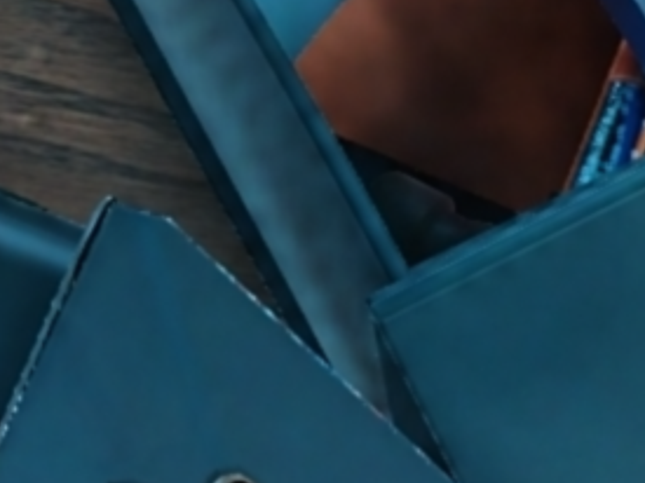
camera-to-surface at [409, 406] minus camera-to-surface at [306, 355]?
68 mm

the depth at the surface at [453, 69]?
268 mm

If I'm looking through this camera, how far away is the surface at [94, 162]?
279 mm

For this image, is the camera closer to the surface at [585, 160] or not, when compared with the surface at [106, 388]?
nope

The surface at [99, 397] — depth?
110 mm

